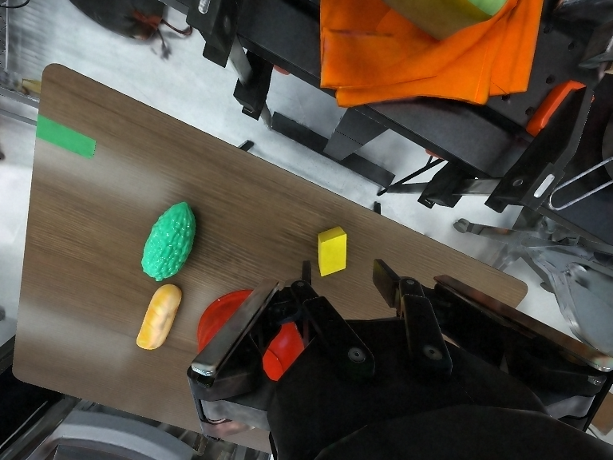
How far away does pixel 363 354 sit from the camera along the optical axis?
0.206 feet

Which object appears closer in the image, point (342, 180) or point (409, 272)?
point (409, 272)

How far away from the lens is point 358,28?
14.0cm

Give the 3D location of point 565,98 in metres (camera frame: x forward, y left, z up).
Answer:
(0.148, -0.204, 0.104)

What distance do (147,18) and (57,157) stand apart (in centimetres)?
85.9

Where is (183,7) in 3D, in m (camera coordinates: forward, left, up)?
(0.153, 0.101, 0.182)

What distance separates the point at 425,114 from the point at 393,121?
0.092 feet

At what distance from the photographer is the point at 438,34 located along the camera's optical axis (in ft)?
0.419

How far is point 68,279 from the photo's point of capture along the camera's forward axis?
24.7cm

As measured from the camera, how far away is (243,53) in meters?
0.168

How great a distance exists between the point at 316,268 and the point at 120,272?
0.256 m

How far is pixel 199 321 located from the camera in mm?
259

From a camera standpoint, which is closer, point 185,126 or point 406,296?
point 406,296

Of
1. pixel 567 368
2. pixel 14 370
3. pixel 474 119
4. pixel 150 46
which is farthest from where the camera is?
pixel 150 46

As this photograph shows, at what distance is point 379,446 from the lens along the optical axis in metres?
0.030

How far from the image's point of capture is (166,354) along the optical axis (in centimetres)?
27.7

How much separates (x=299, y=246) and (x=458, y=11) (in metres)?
0.210
